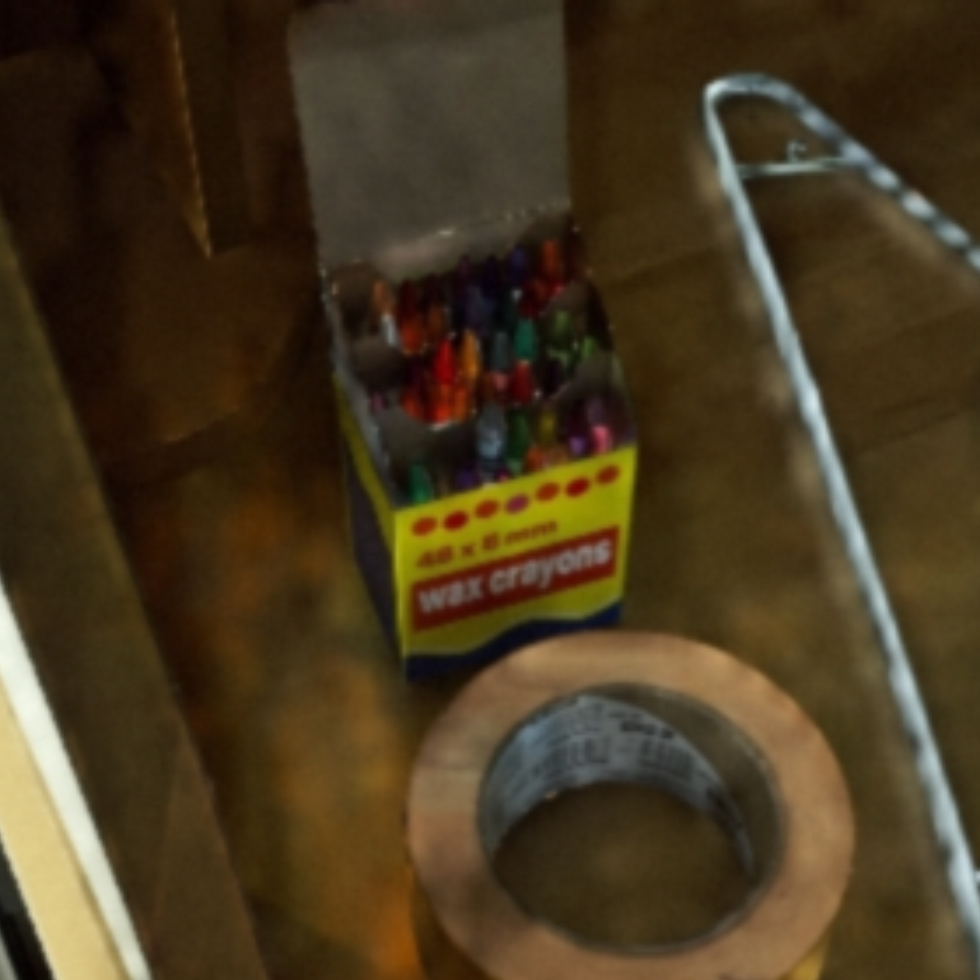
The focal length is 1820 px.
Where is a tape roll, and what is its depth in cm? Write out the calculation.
Pixel: (491, 743)
Endpoints: (406, 864), (854, 864)
Size in pixels = 854 − 406 = 448 px
Real size ≈ 11.5 cm
Distance from the camera = focal length × real size / size in pixels = 1820 × 11.5 / 448 = 46.7 cm
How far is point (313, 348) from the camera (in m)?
0.642
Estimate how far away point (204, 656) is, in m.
0.560
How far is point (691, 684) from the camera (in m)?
0.499
